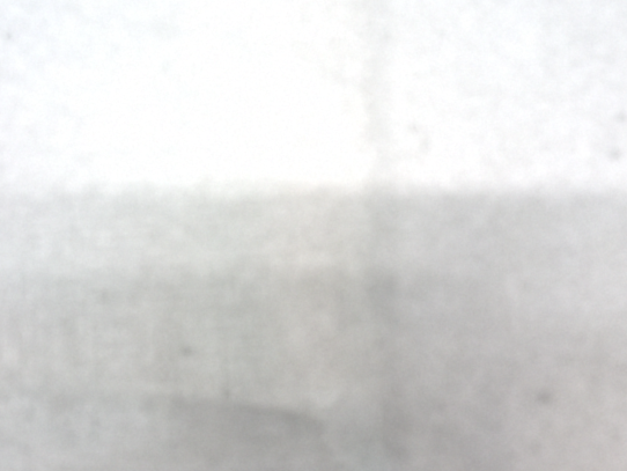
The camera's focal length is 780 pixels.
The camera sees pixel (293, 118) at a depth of 105 mm.
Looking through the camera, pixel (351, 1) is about 106 mm away.
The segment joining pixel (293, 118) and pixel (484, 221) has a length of 29 mm.
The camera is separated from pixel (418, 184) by 104 mm.
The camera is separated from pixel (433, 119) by 104 mm.
